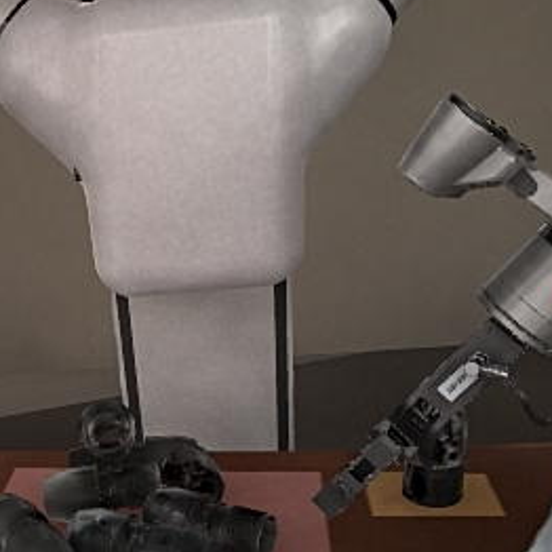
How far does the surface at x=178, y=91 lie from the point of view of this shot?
66.6 centimetres

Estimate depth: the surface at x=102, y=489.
54.7 centimetres

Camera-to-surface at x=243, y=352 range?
92.2 centimetres

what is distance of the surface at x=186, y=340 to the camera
90.8 centimetres

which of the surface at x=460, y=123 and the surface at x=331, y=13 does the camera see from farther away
the surface at x=331, y=13

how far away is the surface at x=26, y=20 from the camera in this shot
66.3 centimetres

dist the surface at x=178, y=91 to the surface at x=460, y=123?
34.9 centimetres

